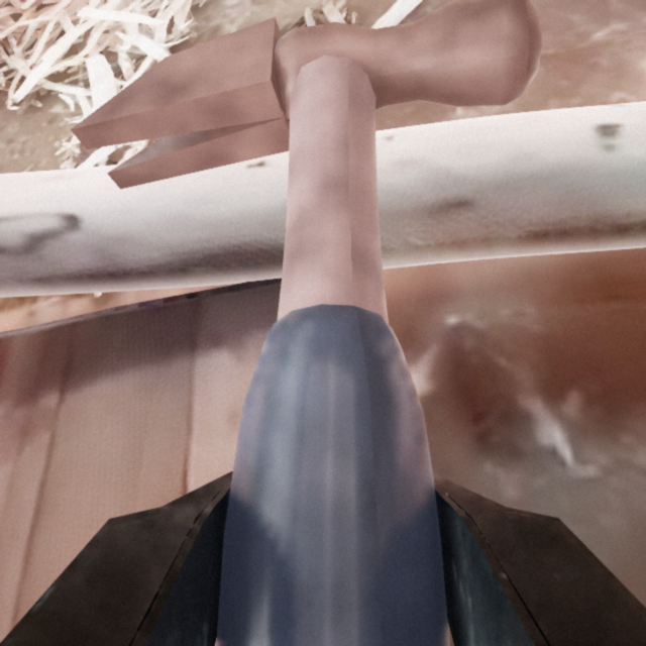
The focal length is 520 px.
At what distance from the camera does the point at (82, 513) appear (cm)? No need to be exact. Looks like 15 centimetres.
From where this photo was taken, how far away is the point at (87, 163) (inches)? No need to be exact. The camera is 11 inches from the point at (87, 163).
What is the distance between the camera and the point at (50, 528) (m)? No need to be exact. It's roughly 0.15 metres from the lens.
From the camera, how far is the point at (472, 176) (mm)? Around 142 millimetres.
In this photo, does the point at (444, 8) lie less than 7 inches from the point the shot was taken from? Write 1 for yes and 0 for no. 1
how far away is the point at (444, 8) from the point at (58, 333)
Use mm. Around 168 millimetres, point to point.
